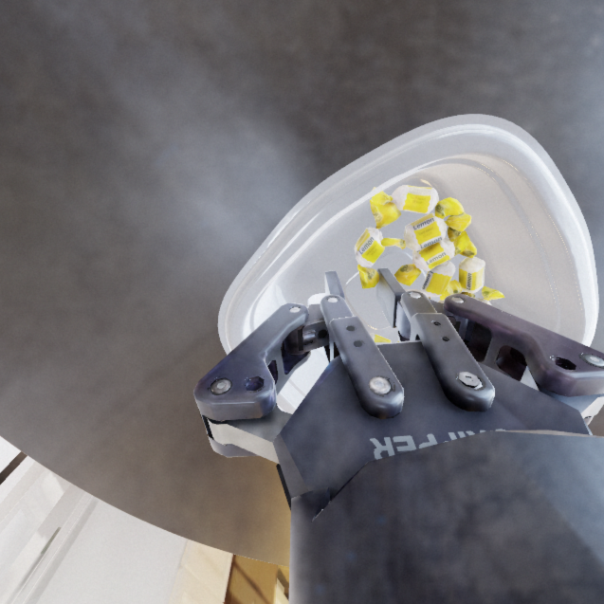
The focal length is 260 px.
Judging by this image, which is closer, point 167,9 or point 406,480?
point 406,480

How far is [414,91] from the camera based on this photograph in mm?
121

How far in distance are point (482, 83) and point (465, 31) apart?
0.080 feet

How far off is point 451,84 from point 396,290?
108 mm

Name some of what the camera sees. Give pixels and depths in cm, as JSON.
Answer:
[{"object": "sweet", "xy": [384, 214], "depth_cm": 14.0}]

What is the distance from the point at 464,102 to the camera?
12.2 cm

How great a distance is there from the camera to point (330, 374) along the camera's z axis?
3.40 inches

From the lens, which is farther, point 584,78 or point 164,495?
point 164,495

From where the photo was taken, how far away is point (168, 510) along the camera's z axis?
32.4 cm

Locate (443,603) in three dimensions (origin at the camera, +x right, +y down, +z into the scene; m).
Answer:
(0.015, 0.031, 0.029)

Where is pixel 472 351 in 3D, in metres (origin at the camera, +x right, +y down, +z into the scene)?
(0.081, 0.022, 0.118)

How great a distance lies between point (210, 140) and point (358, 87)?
8.2 centimetres

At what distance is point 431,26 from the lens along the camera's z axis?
4.25 inches

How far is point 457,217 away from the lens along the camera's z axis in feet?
0.457

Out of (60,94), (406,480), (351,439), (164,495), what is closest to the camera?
(406,480)

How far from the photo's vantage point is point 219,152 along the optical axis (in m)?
0.140

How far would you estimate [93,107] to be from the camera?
13.3 centimetres

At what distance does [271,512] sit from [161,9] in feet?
1.408
